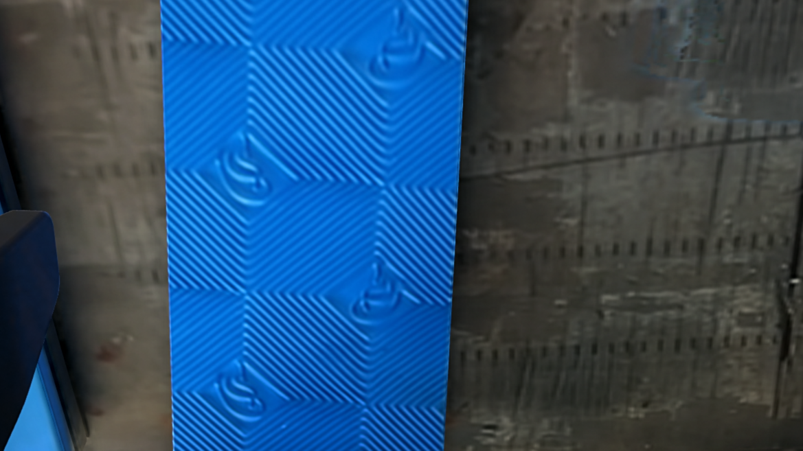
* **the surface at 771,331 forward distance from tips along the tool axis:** 153 millimetres.
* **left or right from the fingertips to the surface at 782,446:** Right.
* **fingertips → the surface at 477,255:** 176 millimetres.
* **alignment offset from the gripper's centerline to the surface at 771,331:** 112 millimetres right; 110 millimetres down.
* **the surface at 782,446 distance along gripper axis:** 153 millimetres.
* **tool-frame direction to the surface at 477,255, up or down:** Down.
